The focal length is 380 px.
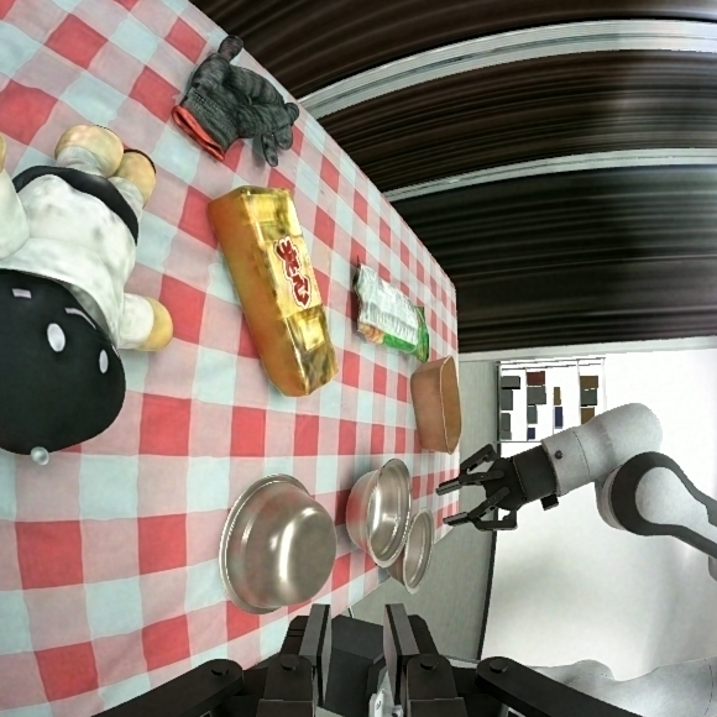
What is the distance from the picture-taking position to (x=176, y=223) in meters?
0.242

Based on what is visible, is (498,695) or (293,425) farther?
(293,425)

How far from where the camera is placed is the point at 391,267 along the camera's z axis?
23.05 inches

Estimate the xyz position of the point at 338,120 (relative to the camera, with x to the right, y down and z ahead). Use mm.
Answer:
(-33, -407, 569)

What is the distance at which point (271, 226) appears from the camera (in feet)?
0.883

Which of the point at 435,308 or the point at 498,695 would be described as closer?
the point at 498,695

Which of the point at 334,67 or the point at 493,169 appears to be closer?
the point at 334,67

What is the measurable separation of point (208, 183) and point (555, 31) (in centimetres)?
46.3

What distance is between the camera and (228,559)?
25.6 cm

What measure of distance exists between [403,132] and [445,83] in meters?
0.175

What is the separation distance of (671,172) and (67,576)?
119.2 centimetres

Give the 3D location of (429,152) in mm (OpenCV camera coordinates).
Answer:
(155, -446, 742)

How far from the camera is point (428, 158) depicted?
77.7 cm

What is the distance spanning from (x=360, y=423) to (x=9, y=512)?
383 millimetres

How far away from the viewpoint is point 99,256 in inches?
5.31

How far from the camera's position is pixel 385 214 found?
58.2 cm

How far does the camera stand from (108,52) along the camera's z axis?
170 millimetres

